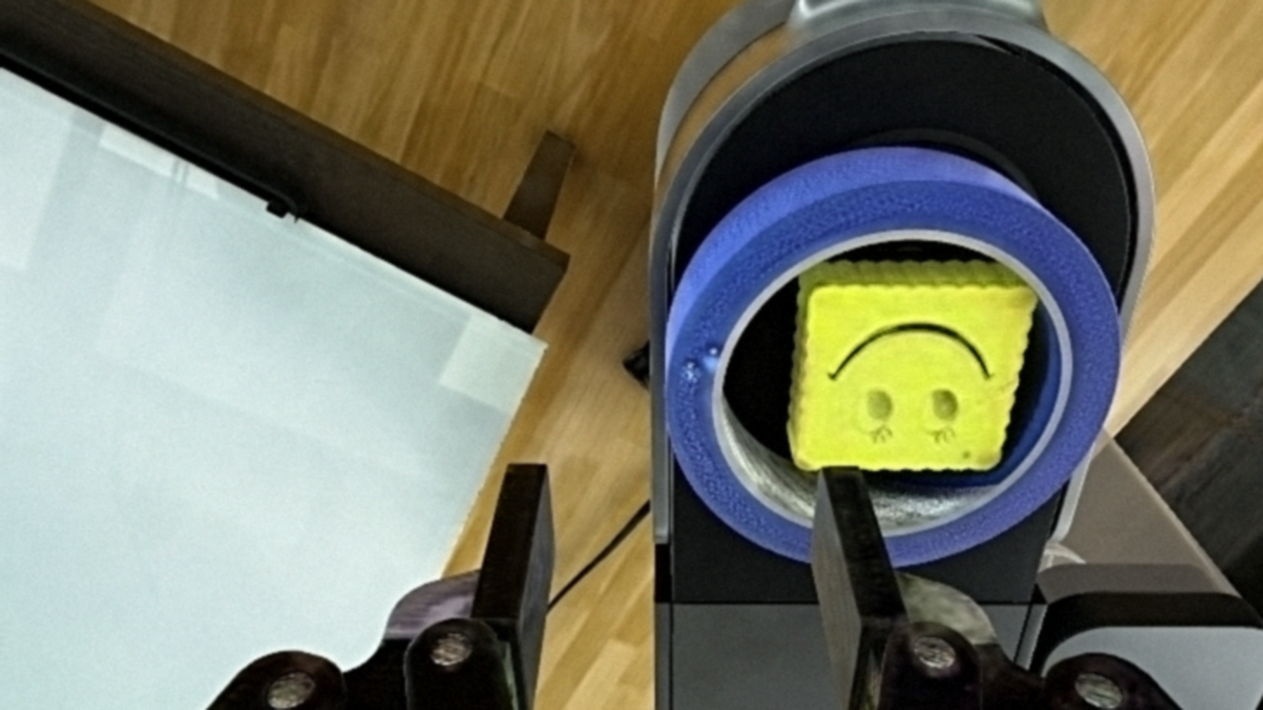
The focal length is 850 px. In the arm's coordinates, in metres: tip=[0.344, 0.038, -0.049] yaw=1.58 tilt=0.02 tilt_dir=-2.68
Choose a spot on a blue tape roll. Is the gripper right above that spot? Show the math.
Blue tape roll: at (726, 466)
Where the gripper would land: (681, 384)
Error right in the image ≈ 0.012 m
Error up in the image ≈ -0.022 m
Image right, in the arm's axes = (cos(yaw), sin(yaw)) = (cos(1.58), sin(1.58)) = (-0.009, 1.000)
Image up, in the arm's axes = (-sin(yaw), cos(yaw)) = (-1.000, -0.009)
Move = error right × image right + error up × image up = 0.012 × (-0.009, 1.000) + (-0.022) × (-1.000, -0.009) = (0.022, 0.012) m
Goal = tip + move = (0.344, 0.038) + (0.022, 0.012) = (0.366, 0.050) m
Distance to move = √(0.022² + 0.012²) = 0.025 m
Lined up (within 0.02 m)? 0.025 ≥ 0.02, so no
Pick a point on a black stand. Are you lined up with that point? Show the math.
Black stand: at (333, 179)
Where the gripper would land: (681, 384)
Error right in the image ≈ -0.125 m
Error up in the image ≈ 0.007 m
Image right, in the arm's axes = (cos(yaw), sin(yaw)) = (cos(1.58), sin(1.58)) = (-0.009, 1.000)
Image up, in the arm's axes = (-sin(yaw), cos(yaw)) = (-1.000, -0.009)
Move = error right × image right + error up × image up = -0.125 × (-0.009, 1.000) + 0.007 × (-1.000, -0.009) = (-0.006, -0.125) m
Goal = tip + move = (0.344, 0.038) + (-0.006, -0.125) = (0.338, -0.087) m
Distance to move = √((-0.006)² + (-0.125)²) = 0.125 m
Lined up (within 0.02 m)? 0.125 ≥ 0.02, so no
